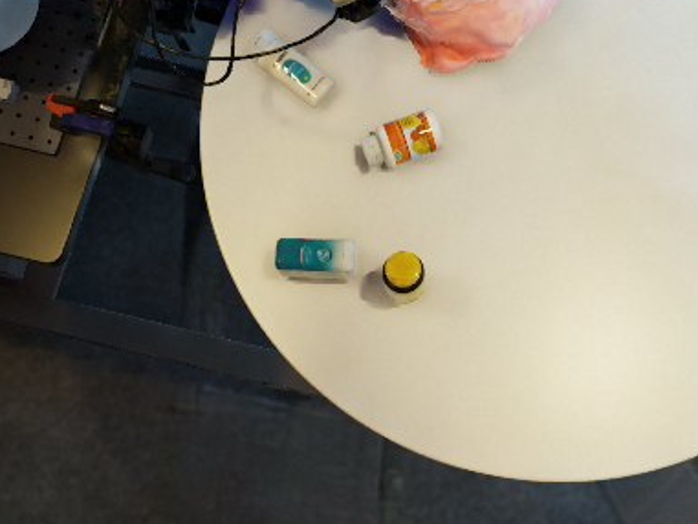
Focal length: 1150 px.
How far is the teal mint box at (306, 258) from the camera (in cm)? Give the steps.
Real size ≈ 9.7 cm
Endpoints: (274, 258), (357, 258)
Size in the image = 357 - 274 = 83 px
Depth = focal length · real size / size in the image = 1150 · 9.7 / 83 = 134.4 cm
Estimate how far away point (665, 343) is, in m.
1.41
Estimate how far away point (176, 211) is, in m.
2.53
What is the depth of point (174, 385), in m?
2.42
